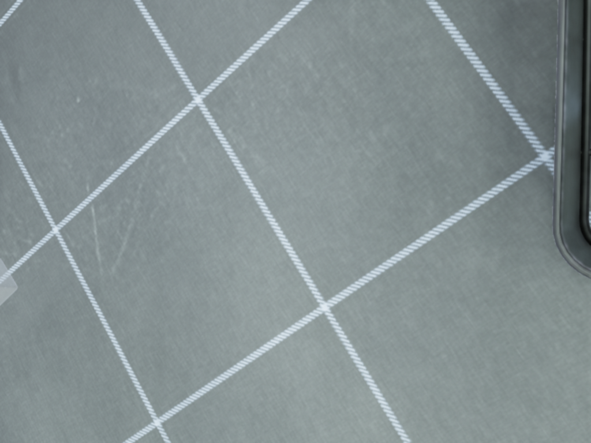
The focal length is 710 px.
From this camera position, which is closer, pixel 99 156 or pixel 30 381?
pixel 99 156

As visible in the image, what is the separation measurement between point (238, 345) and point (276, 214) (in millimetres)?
61

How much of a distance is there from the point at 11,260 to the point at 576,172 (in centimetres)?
28.2

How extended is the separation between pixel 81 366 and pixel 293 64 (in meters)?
0.182

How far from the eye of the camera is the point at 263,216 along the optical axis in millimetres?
304

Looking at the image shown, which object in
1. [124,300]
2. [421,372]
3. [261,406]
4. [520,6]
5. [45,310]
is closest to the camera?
[520,6]

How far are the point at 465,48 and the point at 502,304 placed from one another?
9.6 cm

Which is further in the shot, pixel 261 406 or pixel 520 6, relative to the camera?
pixel 261 406

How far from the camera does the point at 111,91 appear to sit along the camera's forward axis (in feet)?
1.107

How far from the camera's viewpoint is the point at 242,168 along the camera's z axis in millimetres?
308

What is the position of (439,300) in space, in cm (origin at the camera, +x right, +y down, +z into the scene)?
(5.5, 3.0, 27.2)

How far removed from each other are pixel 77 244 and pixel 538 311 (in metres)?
0.218

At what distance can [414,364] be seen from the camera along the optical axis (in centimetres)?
27.7

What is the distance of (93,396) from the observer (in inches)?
13.72

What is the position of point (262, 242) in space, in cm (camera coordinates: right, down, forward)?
(-1.4, 0.9, 30.4)

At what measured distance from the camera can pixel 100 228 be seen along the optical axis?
0.343 meters

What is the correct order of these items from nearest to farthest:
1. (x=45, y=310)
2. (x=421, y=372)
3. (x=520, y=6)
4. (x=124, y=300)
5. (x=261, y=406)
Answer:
(x=520, y=6)
(x=421, y=372)
(x=261, y=406)
(x=124, y=300)
(x=45, y=310)

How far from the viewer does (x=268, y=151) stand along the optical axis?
302 mm

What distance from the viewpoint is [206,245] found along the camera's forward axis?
12.47 inches

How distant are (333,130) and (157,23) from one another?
10.2 centimetres

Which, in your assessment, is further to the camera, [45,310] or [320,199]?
[45,310]

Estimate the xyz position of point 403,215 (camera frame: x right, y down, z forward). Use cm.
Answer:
(4.2, -0.2, 27.7)

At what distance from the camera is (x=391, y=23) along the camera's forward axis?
0.276 meters
